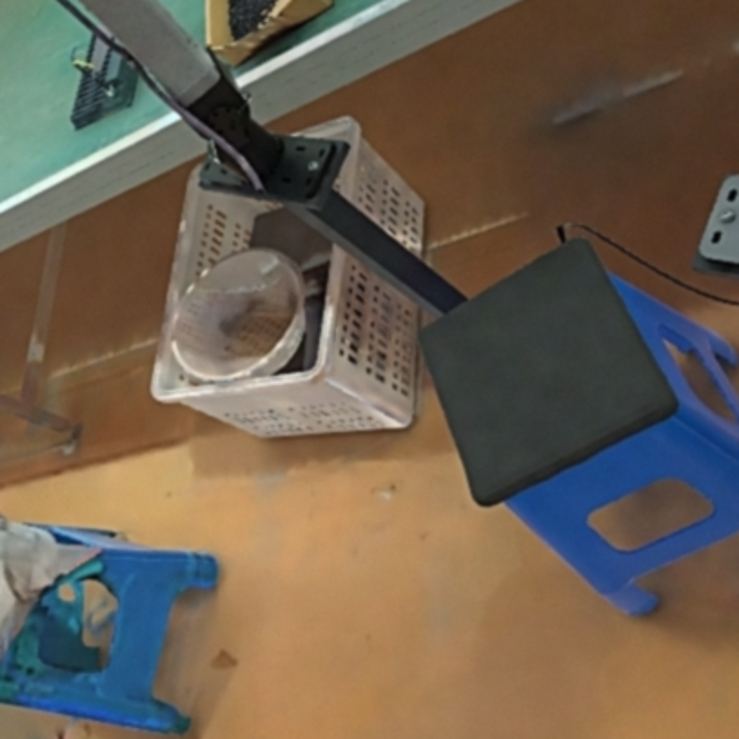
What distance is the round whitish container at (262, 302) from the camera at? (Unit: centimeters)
About 177 centimetres
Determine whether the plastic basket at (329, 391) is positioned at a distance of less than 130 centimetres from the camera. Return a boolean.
False
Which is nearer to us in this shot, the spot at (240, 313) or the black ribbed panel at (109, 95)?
The black ribbed panel at (109, 95)
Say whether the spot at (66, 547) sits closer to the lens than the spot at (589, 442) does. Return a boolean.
False
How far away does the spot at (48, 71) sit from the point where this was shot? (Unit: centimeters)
About 148 centimetres
